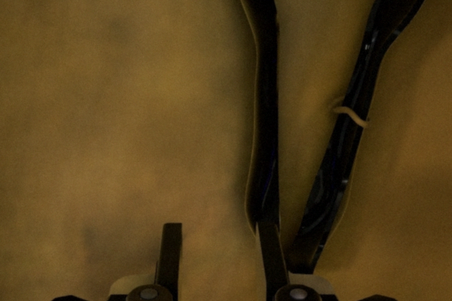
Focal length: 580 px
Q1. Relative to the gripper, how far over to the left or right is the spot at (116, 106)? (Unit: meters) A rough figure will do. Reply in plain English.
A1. The lateral offset of the spot at (116, 106) from the gripper fingertips is 0.04 meters to the left.

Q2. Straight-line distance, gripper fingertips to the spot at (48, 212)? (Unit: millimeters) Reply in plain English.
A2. The distance separating the spot at (48, 212) from the fingertips is 82 millimeters.

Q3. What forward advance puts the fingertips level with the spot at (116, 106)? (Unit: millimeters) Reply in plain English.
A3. The approach depth from the fingertips to the spot at (116, 106) is about 48 millimeters.

